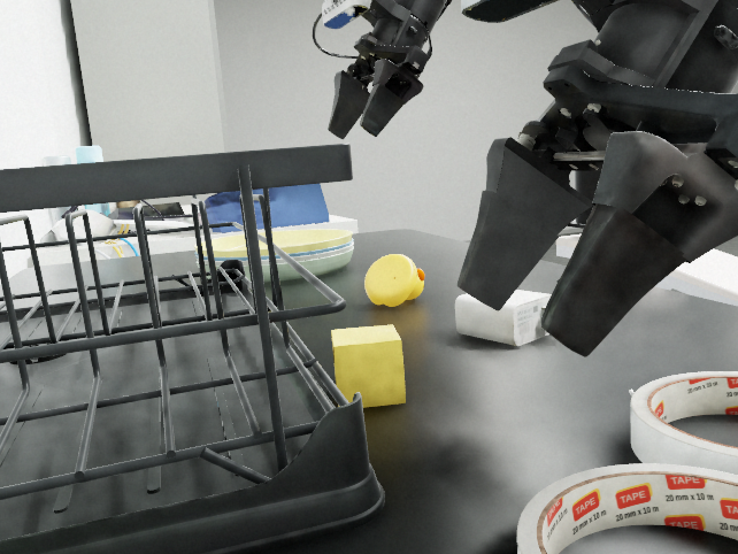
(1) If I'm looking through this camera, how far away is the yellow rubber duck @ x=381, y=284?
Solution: 55.3 cm, roughly.
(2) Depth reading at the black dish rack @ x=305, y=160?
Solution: Maybe 21.5 cm.
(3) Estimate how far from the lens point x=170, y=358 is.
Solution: About 40.7 cm from the camera.
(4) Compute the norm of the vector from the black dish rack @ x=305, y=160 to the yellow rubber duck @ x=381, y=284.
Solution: I'd say 34.2 cm.
